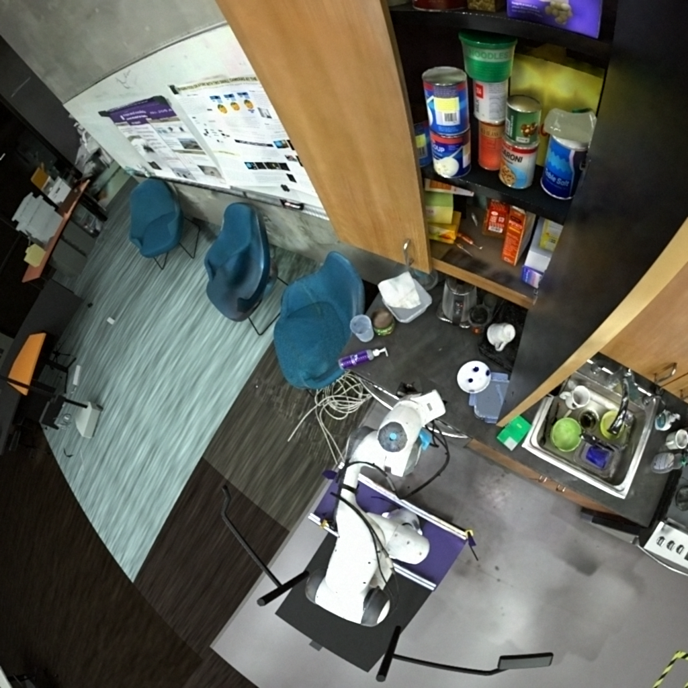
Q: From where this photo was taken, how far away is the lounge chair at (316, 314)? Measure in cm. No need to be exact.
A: 217
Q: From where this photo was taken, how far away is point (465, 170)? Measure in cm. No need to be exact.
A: 62
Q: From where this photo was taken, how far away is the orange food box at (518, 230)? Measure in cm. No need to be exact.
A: 75
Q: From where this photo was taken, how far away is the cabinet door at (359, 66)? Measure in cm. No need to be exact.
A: 45
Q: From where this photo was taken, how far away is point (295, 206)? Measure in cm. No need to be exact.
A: 200
